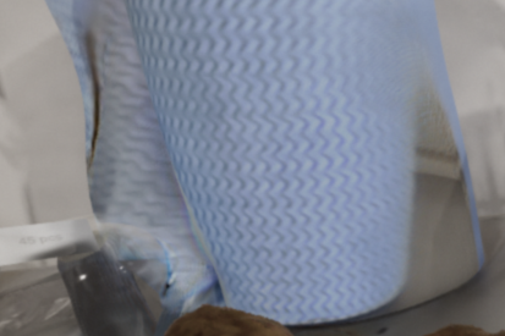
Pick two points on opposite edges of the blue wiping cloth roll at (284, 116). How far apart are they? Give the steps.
Actual size ~ 22.6 cm
Endpoints: (85, 157), (449, 83)
Apparent size = sqrt((449 - 85)**2 + (157 - 83)**2) = 371 px
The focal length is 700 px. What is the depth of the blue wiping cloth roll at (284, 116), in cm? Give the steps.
Depth = focal length * actual size / apparent size = 700 * 22.6 / 371 = 42.6 cm
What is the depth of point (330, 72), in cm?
37.5
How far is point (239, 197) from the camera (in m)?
0.41
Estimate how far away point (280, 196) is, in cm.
40.0
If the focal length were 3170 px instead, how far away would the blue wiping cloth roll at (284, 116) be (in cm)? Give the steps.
Depth = focal length * actual size / apparent size = 3170 * 22.6 / 371 = 193.1 cm
